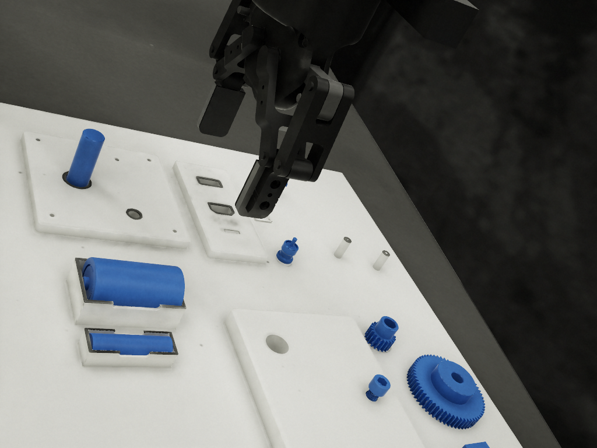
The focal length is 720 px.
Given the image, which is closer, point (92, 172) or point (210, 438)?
point (210, 438)

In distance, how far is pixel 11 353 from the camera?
395 millimetres

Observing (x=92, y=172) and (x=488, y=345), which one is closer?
(x=92, y=172)

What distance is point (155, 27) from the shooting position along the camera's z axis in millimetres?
869

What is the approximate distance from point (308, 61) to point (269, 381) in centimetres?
19.7

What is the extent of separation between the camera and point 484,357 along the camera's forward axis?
62.3 centimetres

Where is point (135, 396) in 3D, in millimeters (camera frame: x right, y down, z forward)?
(-93, 98, 410)

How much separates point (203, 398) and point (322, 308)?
15.3cm

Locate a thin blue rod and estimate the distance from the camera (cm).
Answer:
(125, 345), 41.8 cm

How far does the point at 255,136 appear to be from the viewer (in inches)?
29.86

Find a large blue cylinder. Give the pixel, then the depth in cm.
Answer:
(110,273), 43.2 cm

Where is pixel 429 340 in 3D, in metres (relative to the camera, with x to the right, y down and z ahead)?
(0.109, 0.097, 0.593)

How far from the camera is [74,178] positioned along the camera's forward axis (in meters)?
0.52

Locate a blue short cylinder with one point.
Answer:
(87, 146)

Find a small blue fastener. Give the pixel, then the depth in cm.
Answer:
[380, 384], 48.0 cm

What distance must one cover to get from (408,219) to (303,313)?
0.932ft

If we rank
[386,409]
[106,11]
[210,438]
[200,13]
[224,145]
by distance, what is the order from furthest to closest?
1. [200,13]
2. [106,11]
3. [224,145]
4. [386,409]
5. [210,438]

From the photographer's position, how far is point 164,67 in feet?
2.60

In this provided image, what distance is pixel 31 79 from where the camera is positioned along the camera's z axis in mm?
643

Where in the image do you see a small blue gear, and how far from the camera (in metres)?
[383,334], 0.546 metres

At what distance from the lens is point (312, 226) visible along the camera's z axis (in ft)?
2.14

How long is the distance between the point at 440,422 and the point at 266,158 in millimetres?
241

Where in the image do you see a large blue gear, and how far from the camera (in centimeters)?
(429, 373), 54.0 centimeters
